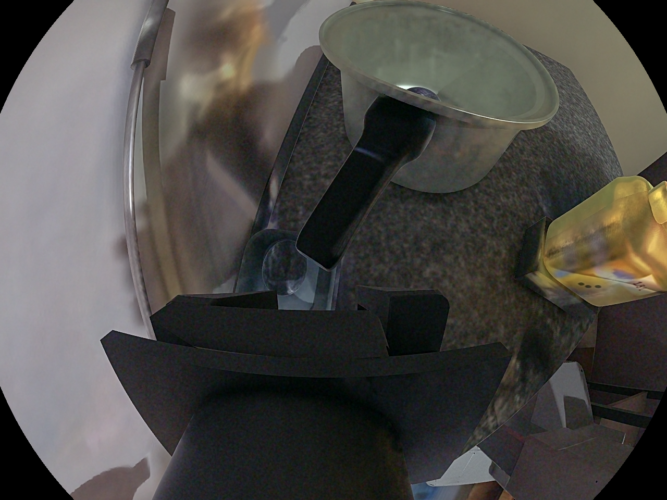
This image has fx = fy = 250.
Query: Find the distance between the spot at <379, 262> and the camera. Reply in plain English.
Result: Close to 27.2 cm.
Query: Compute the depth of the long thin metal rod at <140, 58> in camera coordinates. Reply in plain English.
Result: Depth: 6.8 cm.
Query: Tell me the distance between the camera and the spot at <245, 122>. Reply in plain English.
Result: Depth: 21.2 cm.
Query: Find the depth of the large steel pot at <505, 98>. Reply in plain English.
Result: Looks like 22.6 cm.
